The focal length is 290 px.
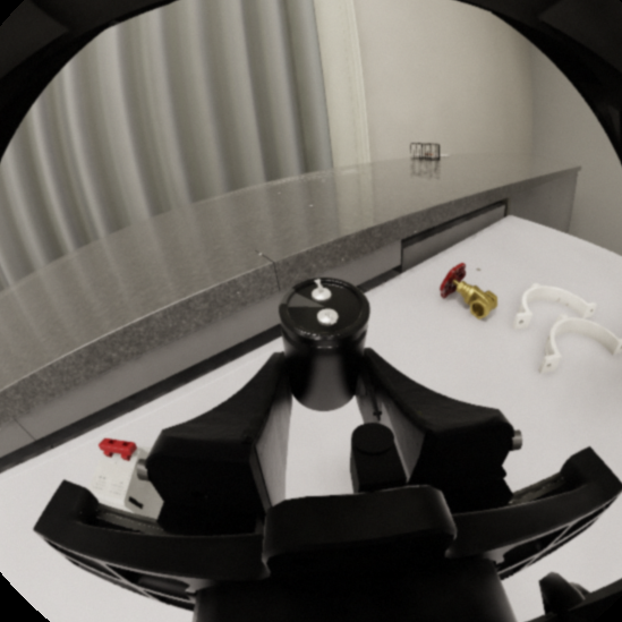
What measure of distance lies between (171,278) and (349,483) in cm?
25.7

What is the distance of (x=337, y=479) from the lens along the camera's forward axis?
0.617 ft

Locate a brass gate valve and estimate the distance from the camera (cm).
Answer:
(477, 307), 31.2 cm

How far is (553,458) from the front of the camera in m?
0.153

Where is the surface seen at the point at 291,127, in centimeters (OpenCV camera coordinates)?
(-6.2, -54.6, 74.7)

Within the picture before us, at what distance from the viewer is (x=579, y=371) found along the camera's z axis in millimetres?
209

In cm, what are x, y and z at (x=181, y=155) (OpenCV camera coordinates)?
(-35.0, -41.0, 64.8)

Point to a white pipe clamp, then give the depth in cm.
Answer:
(573, 325), 24.7 cm

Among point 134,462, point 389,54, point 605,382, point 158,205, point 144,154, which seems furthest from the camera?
point 389,54

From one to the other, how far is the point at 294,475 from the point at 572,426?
0.799ft

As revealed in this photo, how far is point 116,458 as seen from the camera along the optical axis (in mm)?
146

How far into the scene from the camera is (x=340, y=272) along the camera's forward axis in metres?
0.368

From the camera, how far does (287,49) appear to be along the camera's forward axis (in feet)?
1.973

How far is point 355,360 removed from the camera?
90 mm

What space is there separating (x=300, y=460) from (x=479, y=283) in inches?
13.23

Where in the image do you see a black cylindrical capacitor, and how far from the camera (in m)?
(313, 354), 0.083 m

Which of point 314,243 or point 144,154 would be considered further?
point 144,154

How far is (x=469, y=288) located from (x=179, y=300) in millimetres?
318

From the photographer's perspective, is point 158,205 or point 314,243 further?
point 158,205

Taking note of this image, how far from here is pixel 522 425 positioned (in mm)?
187
